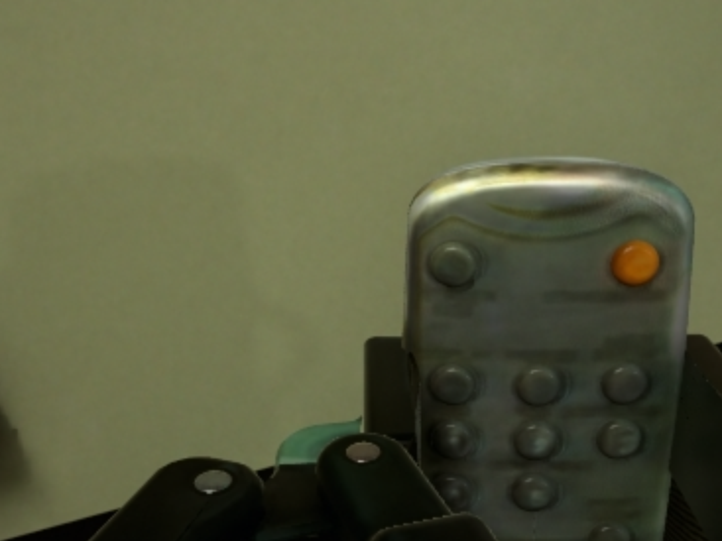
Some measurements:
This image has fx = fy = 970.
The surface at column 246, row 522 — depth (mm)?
About 111 millimetres.
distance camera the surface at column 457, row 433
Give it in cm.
About 15.9 centimetres.
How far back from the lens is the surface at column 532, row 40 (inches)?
About 8.6 inches.
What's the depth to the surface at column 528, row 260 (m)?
About 0.148 metres.
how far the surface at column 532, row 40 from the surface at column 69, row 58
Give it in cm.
About 10.4 centimetres.
